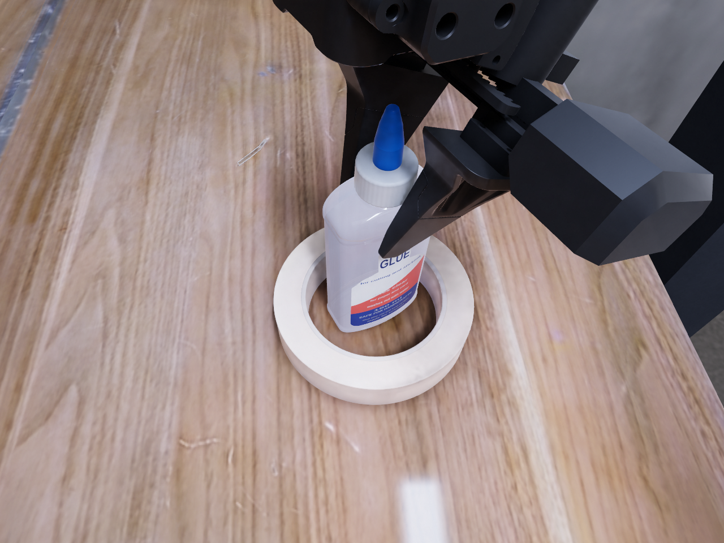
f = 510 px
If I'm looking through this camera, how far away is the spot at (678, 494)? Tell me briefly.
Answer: Depth: 26.1 centimetres.
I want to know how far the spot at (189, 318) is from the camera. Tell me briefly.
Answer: Close to 31.1 centimetres.
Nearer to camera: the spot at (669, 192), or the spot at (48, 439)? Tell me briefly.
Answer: Looks like the spot at (669, 192).
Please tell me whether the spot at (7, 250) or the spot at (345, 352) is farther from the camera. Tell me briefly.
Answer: I'd go with the spot at (7, 250).
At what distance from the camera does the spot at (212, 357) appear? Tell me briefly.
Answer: The camera is 29.7 centimetres from the spot at (212, 357).
